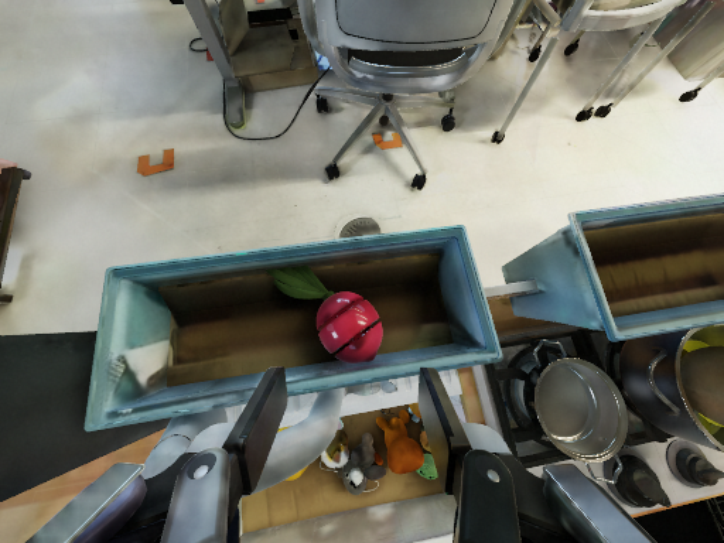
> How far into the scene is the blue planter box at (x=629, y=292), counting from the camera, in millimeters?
206 millimeters.
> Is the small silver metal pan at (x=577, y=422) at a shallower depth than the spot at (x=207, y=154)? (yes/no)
Yes.
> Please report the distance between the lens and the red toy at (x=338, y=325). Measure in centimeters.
16.0 centimeters.
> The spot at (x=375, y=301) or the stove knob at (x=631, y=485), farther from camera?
The stove knob at (x=631, y=485).
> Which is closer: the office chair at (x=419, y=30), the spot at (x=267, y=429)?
The spot at (x=267, y=429).
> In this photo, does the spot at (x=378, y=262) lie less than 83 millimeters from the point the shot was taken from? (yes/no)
No.
